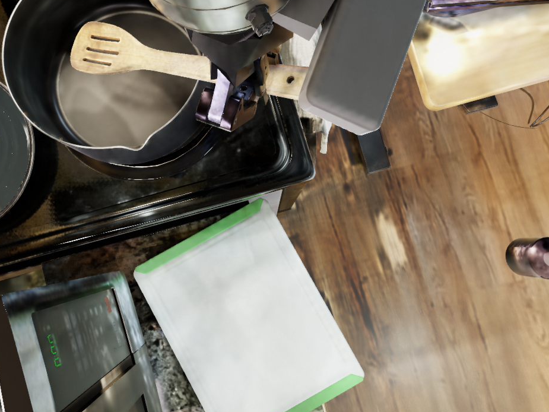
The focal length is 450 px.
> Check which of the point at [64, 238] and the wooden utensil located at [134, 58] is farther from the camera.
point at [64, 238]
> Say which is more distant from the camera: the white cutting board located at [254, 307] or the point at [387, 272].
point at [387, 272]
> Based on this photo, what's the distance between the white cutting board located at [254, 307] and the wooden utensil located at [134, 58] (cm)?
33.0
